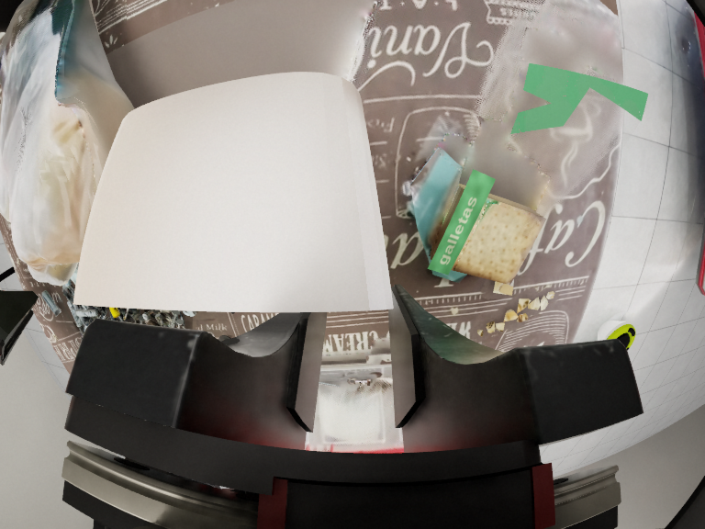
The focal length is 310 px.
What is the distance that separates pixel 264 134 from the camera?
0.327 feet

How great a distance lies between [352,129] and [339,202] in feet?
0.104

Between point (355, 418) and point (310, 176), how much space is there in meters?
0.255

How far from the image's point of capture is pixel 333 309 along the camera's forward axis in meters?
0.088

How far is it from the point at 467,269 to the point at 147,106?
0.210 metres

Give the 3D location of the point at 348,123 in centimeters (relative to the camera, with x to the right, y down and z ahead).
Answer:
(-0.2, -5.2, 10.7)

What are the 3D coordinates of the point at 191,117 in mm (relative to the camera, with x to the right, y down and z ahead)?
(-65, -59, 104)

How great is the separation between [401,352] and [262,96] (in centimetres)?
10.7

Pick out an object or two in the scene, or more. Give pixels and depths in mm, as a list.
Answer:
- white container (251,200): 94 mm

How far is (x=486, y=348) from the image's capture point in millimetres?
70

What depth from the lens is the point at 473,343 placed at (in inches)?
2.98

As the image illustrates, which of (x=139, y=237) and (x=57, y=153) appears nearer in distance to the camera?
(x=139, y=237)

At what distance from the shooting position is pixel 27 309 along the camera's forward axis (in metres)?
0.204

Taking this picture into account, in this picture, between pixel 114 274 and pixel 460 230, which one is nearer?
pixel 114 274

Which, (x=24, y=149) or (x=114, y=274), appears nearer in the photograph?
(x=114, y=274)

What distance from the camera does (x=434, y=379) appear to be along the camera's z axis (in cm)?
6.9

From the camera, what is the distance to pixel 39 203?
129 mm

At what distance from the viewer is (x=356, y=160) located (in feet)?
0.344
